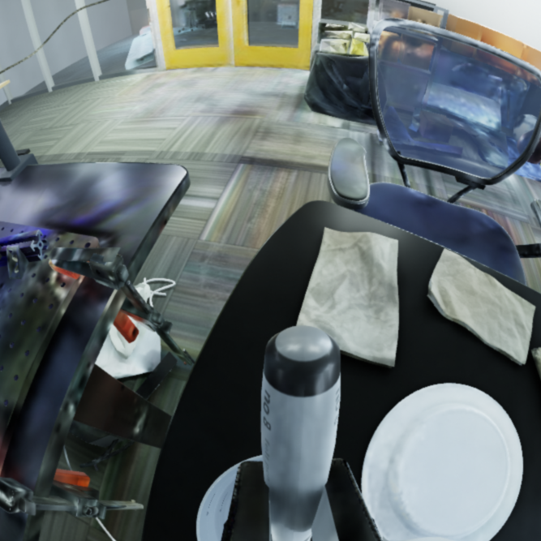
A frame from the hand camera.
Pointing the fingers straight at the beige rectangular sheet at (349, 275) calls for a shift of 81 mm right and 89 mm up.
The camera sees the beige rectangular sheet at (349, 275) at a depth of 358 mm.
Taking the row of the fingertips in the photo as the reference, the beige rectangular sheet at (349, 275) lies above it.
